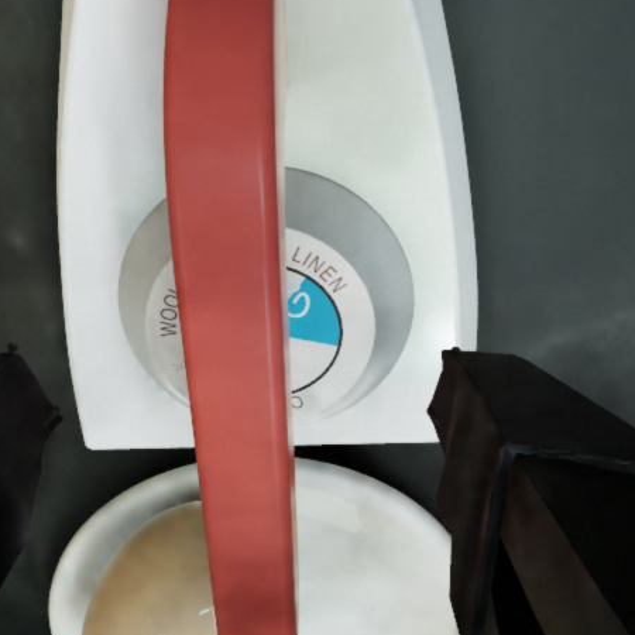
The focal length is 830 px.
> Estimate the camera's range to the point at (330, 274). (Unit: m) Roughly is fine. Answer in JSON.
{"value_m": 0.12}
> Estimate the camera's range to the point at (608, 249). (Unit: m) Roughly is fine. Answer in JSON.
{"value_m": 0.16}
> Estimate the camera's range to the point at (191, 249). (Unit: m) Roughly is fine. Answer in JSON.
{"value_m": 0.07}
